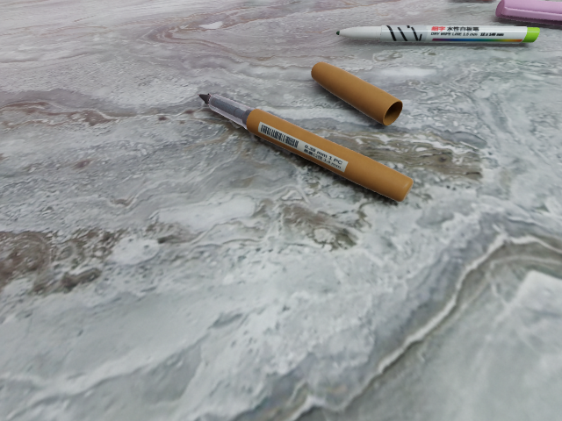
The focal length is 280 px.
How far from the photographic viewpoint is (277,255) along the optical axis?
9.9cm

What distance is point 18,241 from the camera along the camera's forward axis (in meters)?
0.109

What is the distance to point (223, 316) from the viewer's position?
0.086 meters

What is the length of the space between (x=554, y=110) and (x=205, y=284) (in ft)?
0.614

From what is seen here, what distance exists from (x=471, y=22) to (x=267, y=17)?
17.0 cm

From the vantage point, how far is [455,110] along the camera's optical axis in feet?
0.488

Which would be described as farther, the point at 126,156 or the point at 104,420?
the point at 126,156

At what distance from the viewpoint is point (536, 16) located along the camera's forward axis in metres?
0.207

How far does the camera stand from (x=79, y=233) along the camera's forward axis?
0.359 feet

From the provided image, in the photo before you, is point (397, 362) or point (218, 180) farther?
point (218, 180)

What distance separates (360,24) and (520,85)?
0.436 ft

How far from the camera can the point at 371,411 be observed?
0.069 metres

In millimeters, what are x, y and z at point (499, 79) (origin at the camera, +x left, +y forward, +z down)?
(-129, 167, -77)

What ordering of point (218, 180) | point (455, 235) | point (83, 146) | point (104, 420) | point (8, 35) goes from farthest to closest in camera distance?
point (8, 35) → point (83, 146) → point (218, 180) → point (455, 235) → point (104, 420)

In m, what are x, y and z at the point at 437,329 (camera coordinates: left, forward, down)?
(-0.045, 0.081, 0.034)

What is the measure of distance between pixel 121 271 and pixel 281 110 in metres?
0.113

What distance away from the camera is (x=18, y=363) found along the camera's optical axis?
0.081 meters
